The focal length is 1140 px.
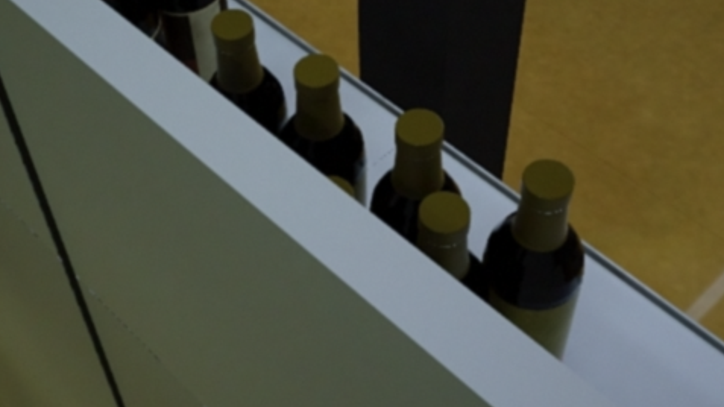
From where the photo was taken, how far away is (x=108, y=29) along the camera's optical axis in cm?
51.8

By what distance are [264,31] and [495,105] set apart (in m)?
0.41

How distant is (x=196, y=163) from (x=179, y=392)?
12.80 inches

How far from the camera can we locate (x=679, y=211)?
96.37 inches

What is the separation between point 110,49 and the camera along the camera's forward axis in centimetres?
51.0

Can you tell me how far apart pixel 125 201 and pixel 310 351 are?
142mm

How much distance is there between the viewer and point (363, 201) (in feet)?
2.98

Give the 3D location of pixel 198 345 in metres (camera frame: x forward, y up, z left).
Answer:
(0.655, -0.081, 0.094)

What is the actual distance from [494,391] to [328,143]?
450mm

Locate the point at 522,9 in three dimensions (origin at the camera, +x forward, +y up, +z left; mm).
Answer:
(1373, 231, -190)

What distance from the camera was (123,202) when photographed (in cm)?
59.4

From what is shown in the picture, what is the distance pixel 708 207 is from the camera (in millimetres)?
2454

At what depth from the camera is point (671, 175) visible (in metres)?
2.50

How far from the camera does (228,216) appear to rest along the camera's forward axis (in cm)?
48.7

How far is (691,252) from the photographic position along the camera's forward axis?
2.39 meters

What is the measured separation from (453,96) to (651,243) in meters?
1.16

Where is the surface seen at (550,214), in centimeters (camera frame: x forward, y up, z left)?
(75.2, -0.7, -12.0)

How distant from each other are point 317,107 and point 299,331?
1.081ft
